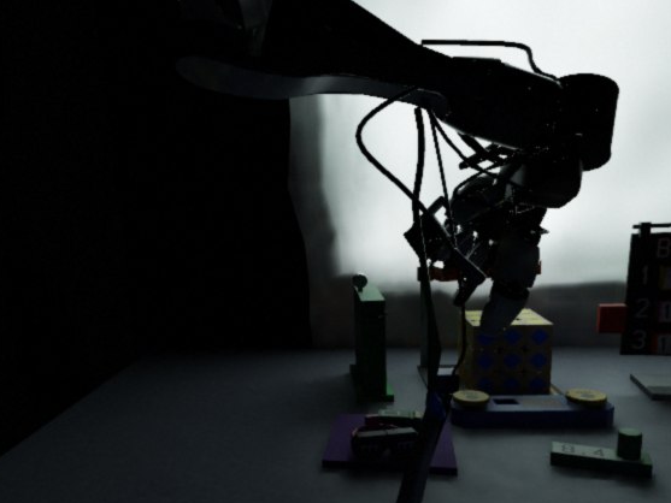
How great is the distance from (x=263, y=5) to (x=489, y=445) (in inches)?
17.82

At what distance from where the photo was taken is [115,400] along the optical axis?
733 millimetres

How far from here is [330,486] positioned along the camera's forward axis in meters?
0.50

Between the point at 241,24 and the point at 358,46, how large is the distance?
3.50 inches

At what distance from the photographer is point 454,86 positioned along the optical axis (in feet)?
1.53

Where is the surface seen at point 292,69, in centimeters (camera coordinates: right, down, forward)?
(-3.3, -12.4, 41.9)

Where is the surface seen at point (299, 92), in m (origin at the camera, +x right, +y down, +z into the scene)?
(-0.031, -0.119, 0.456)

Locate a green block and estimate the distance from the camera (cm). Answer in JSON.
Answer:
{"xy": [612, 459], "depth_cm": 53.6}

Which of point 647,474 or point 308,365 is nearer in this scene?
point 647,474

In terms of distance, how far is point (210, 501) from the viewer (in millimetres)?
473

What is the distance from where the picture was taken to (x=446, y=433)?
23.68 inches

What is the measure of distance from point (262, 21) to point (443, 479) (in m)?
0.41

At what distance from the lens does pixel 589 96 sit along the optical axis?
500 millimetres

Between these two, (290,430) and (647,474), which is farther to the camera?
(290,430)

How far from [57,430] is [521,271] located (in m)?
0.55

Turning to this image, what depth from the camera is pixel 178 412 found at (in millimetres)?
687

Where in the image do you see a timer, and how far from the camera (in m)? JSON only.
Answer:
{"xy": [569, 406], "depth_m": 0.646}

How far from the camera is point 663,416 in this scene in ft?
2.19
